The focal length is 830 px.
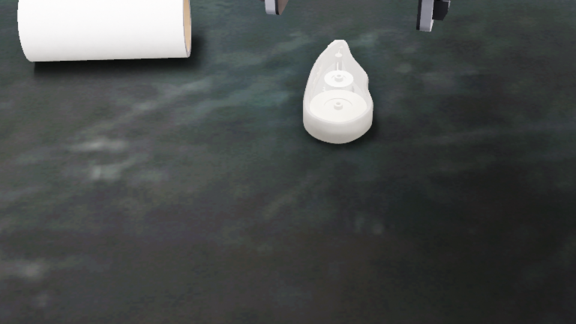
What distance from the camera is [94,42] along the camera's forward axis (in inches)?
20.05

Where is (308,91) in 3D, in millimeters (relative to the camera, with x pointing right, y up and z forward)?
(12, 41, 483)

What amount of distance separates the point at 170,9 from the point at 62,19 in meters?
0.065

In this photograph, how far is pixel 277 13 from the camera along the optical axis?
0.411 m

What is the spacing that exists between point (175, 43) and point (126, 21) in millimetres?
32

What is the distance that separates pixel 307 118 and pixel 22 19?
18.6cm

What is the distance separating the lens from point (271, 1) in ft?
1.335

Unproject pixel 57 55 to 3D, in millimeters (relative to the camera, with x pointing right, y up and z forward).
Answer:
(-143, 66, 518)

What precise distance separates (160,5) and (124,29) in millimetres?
26

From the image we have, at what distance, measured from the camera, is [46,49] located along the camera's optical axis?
51.2 centimetres

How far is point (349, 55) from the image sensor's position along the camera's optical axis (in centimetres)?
51.0

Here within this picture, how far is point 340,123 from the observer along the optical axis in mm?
459

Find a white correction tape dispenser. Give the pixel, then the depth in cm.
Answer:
(344, 118), 46.3 cm

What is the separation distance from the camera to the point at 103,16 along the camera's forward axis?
504 millimetres

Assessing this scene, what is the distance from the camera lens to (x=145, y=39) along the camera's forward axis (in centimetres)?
50.9
